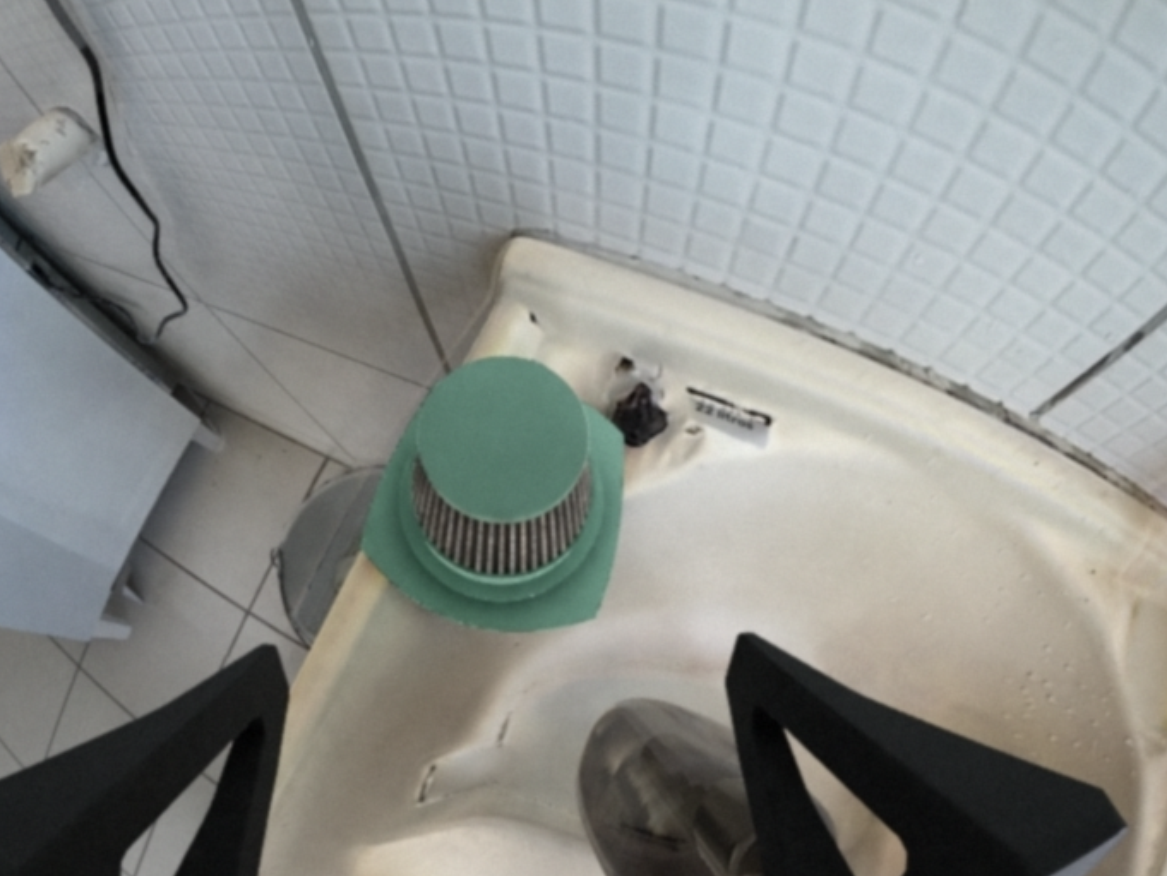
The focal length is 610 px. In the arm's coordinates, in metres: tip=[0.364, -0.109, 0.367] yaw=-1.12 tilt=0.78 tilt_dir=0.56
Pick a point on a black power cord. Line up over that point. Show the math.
Black power cord: at (71, 33)
Spot straight below the gripper: (554, 668)
Offset right in the picture ≈ -0.233 m
Offset up in the picture ≈ 0.290 m
Picture right, in the arm's axes = (cos(yaw), sin(yaw)) = (cos(-1.12), sin(-1.12)) = (0.436, -0.900)
Picture up, in the arm's axes = (-sin(yaw), cos(yaw)) = (0.900, 0.436)
Move = offset right * picture right + offset up * picture up = -0.233 * (0.436, -0.900) + 0.290 * (0.900, 0.436) = (0.159, 0.336) m
Target = tip + move = (0.364, -0.109) + (0.159, 0.336) = (0.523, 0.227) m
Length of the move = sqrt(0.159^2 + 0.336^2) = 0.372 m
Lined up already (within 0.02 m)? 0.372 >= 0.02, so no
